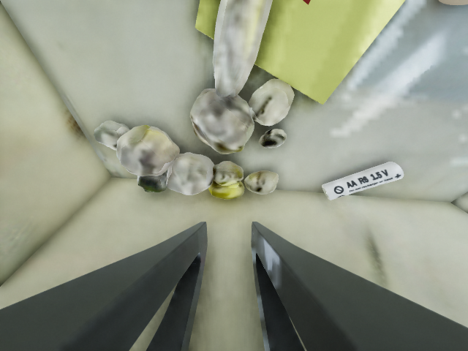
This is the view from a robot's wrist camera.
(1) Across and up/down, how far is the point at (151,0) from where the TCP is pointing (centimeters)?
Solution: left by 3; up by 11
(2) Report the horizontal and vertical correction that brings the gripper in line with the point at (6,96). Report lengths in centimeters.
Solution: left by 11; up by 7
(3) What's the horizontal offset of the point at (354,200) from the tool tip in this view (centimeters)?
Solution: right by 11
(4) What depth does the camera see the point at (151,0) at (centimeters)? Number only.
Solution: 6
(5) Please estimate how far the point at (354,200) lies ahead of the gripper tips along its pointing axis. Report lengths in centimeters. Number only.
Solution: 6
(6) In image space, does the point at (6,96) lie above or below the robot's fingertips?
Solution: above
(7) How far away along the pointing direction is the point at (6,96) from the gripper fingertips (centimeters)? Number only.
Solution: 1
